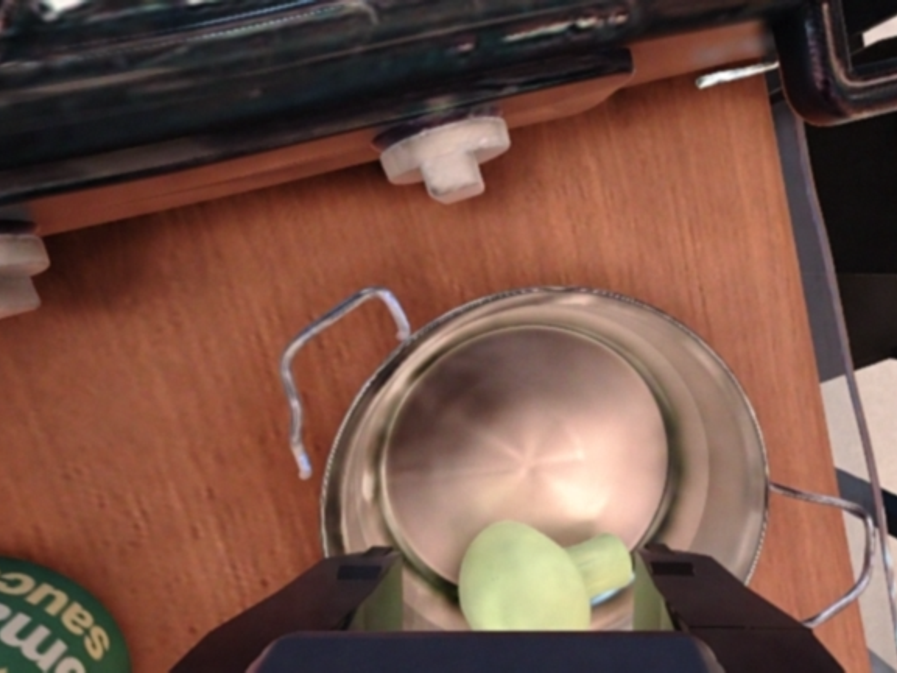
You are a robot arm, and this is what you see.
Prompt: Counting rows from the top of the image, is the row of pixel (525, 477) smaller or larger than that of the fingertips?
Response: Smaller

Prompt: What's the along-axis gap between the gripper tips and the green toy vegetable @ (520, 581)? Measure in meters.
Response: 0.019 m

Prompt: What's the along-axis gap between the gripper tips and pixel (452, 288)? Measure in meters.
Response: 0.046 m

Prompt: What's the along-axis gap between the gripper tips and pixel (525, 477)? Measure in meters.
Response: 0.048 m

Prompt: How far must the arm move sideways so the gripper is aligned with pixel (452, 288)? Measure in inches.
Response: Left by 0.7 in

